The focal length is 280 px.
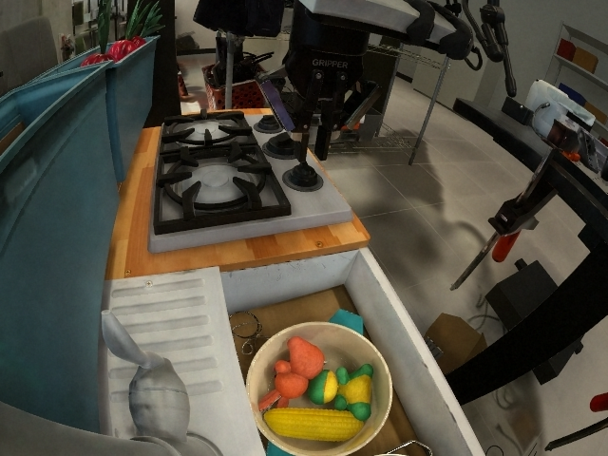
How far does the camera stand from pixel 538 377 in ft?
2.09

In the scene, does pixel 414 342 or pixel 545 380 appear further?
pixel 545 380

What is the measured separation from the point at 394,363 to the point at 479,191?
1.84m

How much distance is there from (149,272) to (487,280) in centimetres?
129.6

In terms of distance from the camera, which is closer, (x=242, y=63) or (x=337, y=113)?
(x=337, y=113)

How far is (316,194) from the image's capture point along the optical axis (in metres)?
0.32

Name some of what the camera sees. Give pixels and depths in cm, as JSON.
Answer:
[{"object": "stove", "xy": [228, 168], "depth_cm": 31.8}, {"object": "red toy radish", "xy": [151, 28], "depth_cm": 26.4}, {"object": "small yellow green plush frog", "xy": [354, 388], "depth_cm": 22.5}, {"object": "gray faucet lever", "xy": [165, 399], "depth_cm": 10.2}, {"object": "yellow toy corn", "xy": [304, 427], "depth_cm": 19.8}, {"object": "small pink plush rabbit", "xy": [301, 355], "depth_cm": 23.1}]

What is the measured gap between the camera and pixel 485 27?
312mm

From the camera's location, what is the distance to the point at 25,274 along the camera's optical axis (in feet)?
0.21

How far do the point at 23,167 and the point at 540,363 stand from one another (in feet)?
1.77

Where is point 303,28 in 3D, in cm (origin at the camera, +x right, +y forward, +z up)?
(0.0, 19.3, 16.9)

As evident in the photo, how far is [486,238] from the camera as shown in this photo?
1.27 metres

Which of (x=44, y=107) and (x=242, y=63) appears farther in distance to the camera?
(x=242, y=63)

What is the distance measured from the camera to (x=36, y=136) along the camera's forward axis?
6.9 cm

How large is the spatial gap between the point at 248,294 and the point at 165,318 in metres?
0.11

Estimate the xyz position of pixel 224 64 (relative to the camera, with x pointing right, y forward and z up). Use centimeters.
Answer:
(-34.1, 101.4, 70.4)

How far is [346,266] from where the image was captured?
0.32 m

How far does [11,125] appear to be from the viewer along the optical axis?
4.43 inches
